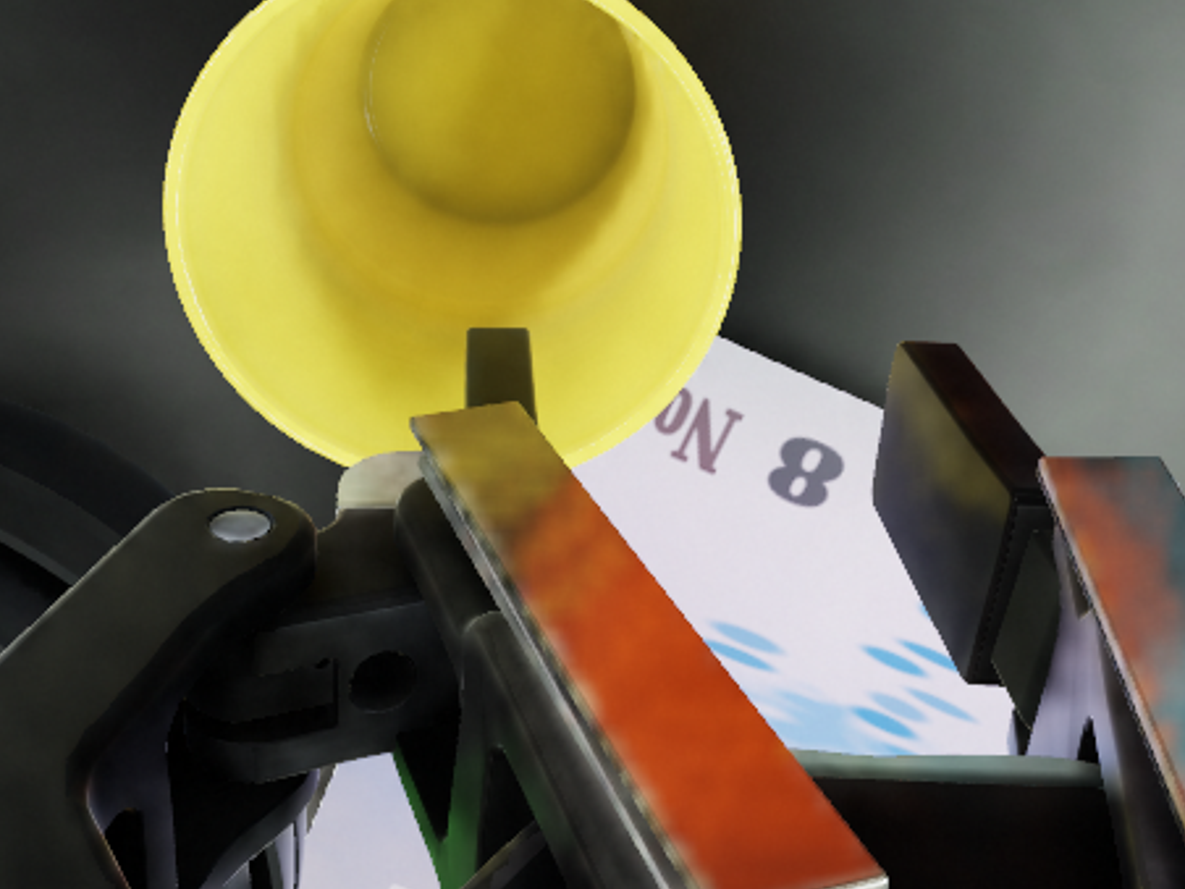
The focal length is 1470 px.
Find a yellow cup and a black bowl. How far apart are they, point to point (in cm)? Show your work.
Yellow cup: pixel (507, 177), depth ≈ 27.7 cm
Black bowl: pixel (103, 473), depth ≈ 26.6 cm
Difference across the image ≈ 9.1 cm
Depth difference = 27.7 − 26.6 = 1.1 cm
Distance = √(difference across the image² + depth difference²) = √(9.1² + 1.1²) = 9.2 cm
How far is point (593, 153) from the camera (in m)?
0.27
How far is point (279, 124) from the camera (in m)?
0.23
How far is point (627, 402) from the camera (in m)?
0.21
